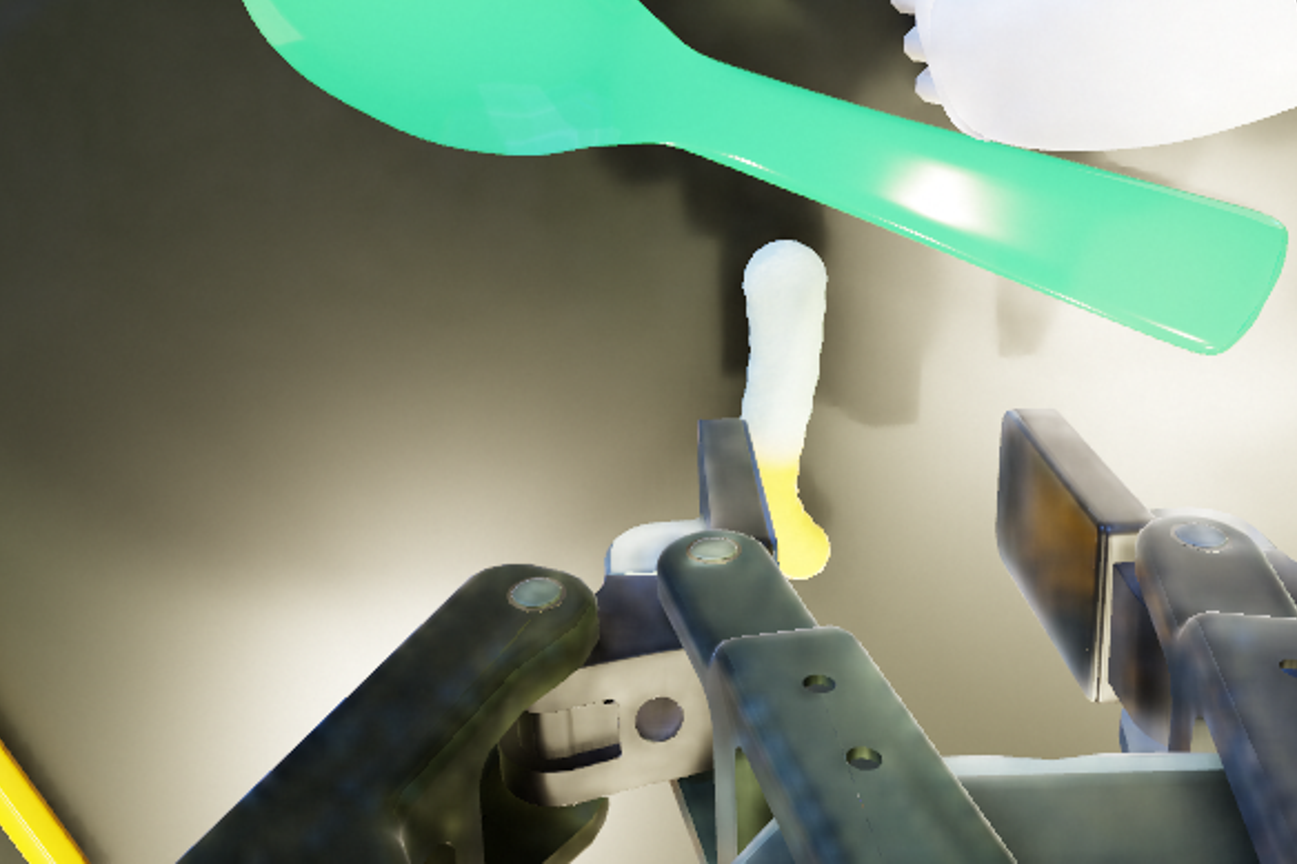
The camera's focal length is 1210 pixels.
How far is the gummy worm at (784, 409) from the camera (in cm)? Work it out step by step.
True span ≈ 1.0 cm
Edge pixels: (742, 410), (810, 409)
Apparent span = √((810 − 742)² + (410 − 409)²) = 68 px
Distance = focal length × true span / apparent span = 1210 × 1.0 / 68 = 17.8 cm
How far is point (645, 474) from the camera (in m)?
0.193
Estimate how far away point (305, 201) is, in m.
0.178
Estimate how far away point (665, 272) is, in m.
0.183
